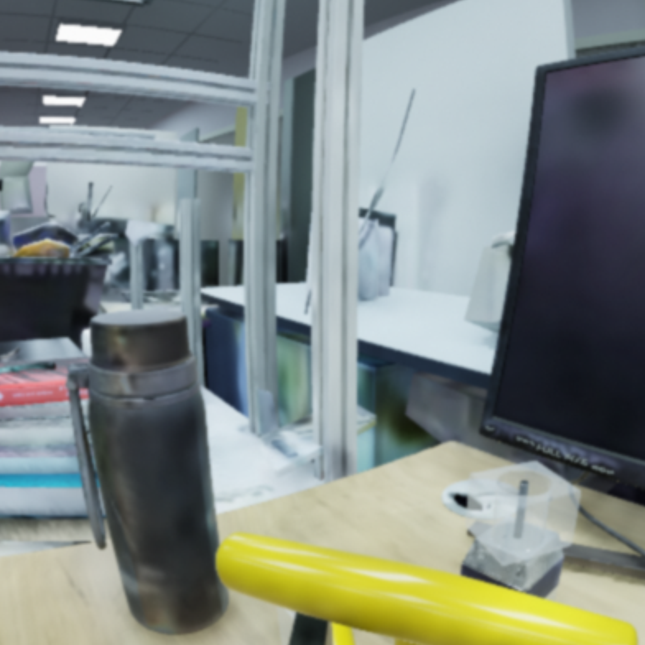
farther from lens, the yellow hex key located at (535, 637) or the large dark grey bottle located at (162, 461) - The large dark grey bottle.
measured depth of point (295, 588) - 87 millimeters.
3D dist the stacked book located at (71, 502) to point (607, 619) - 573 millimeters.
point (213, 352) observed depth - 1872 millimeters.
point (607, 619) z distance from camera - 69 millimeters.
range to the stacked book located at (71, 502) - 512 millimeters.
